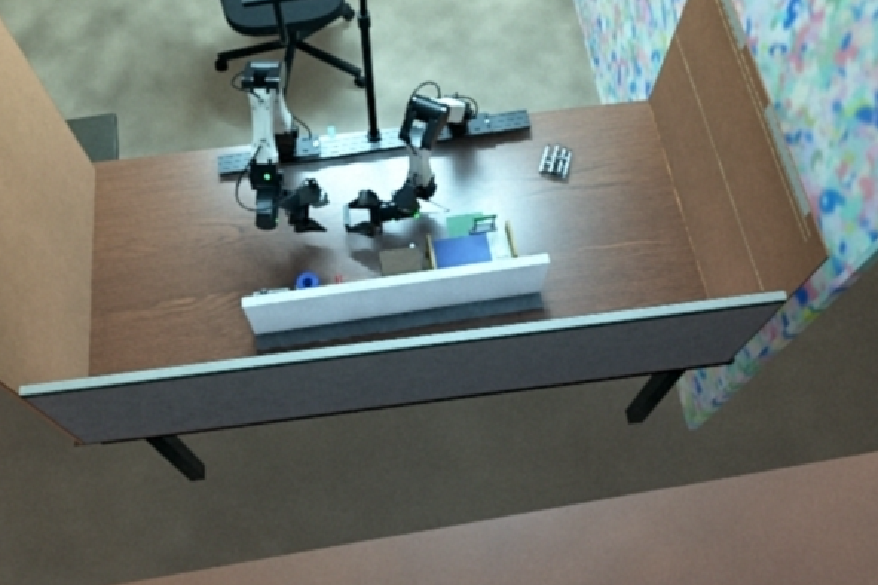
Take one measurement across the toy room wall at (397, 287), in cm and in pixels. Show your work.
Physical span ≈ 76.8 cm
Edges: (245, 311), (548, 265)
Apparent span = √((548 - 245)² + (311 - 265)²) = 306 px
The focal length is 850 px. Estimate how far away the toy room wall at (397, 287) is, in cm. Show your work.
Depth = focal length × physical span / apparent span = 850 × 76.8 / 306 = 213.3 cm
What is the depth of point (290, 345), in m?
2.251
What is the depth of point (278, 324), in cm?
223.1
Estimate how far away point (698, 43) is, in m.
2.172
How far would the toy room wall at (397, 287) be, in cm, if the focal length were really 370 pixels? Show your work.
Depth = focal length × physical span / apparent span = 370 × 76.8 / 306 = 92.9 cm
